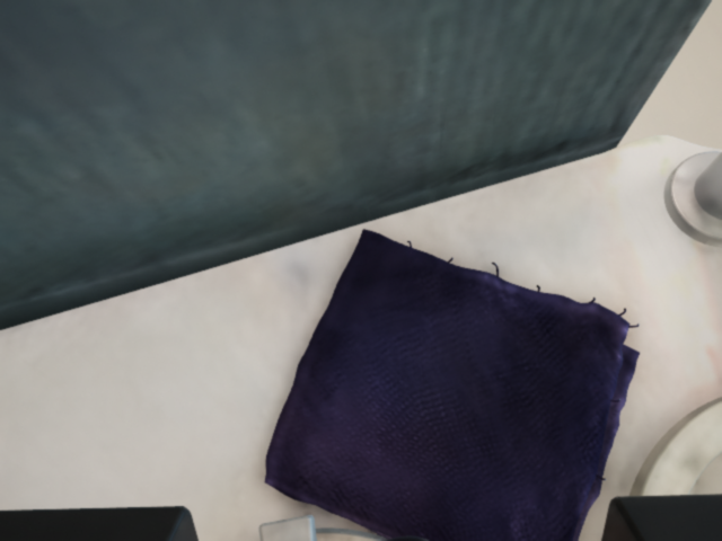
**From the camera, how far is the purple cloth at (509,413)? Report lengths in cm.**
22.5 cm

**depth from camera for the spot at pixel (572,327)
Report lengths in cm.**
23.5 cm

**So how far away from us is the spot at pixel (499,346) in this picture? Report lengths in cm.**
23.4 cm

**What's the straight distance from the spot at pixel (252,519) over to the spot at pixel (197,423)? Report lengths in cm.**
4.0 cm

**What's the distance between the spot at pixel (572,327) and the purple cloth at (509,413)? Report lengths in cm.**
4.1 cm

